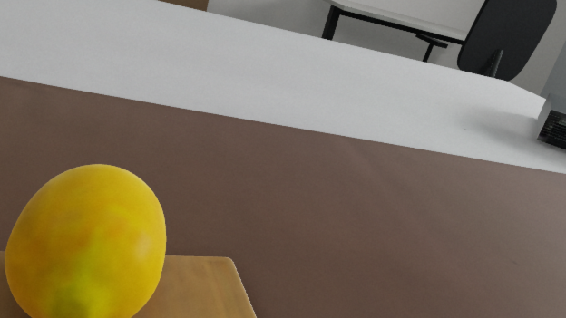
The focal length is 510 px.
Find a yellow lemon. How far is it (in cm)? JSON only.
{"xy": [94, 232], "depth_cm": 19.2}
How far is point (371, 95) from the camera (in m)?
0.882
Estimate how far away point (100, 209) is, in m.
0.199
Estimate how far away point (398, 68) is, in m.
1.258
